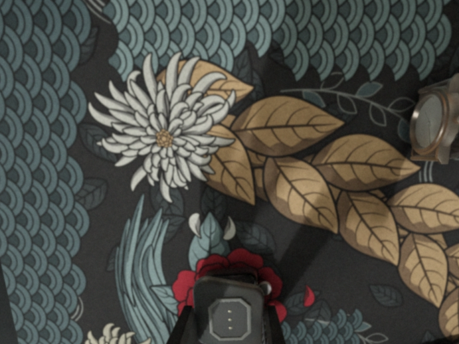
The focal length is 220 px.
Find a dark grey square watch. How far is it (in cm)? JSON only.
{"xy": [226, 317], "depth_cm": 11.7}
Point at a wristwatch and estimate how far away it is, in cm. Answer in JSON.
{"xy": [430, 139], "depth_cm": 9.6}
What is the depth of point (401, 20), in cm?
10.8
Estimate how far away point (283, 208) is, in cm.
12.5
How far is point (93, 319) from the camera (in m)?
0.139
